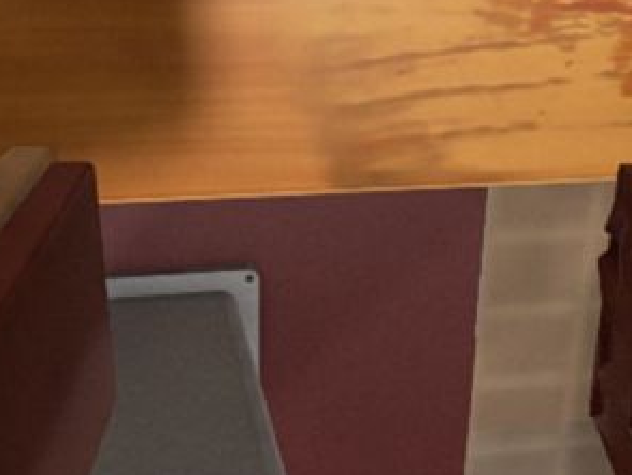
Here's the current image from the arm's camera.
point (338, 284) camera depth (millimeters)	843
est. distance point (65, 211) to point (254, 289) (millimeters)	753
point (355, 383)-point (65, 299) closer to camera	point (65, 299)
sensor-to-point (254, 289) distance (millimeters)	815
point (65, 211) vs point (424, 248) nearer	point (65, 211)
3D dist point (65, 299) to point (424, 248) (millimeters)	789
camera range to point (269, 237) (millimeters)	812
dist point (355, 383) to point (269, 237) (millimeters)	168
